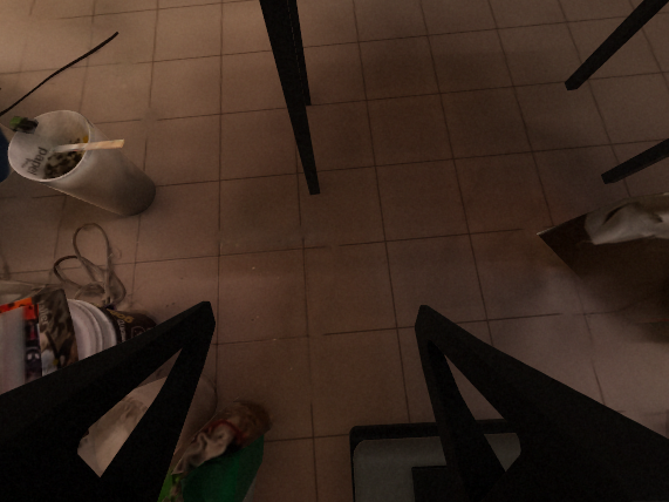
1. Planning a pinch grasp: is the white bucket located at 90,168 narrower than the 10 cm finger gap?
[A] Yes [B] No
B
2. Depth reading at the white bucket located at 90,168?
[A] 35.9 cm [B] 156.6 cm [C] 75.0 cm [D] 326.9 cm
C
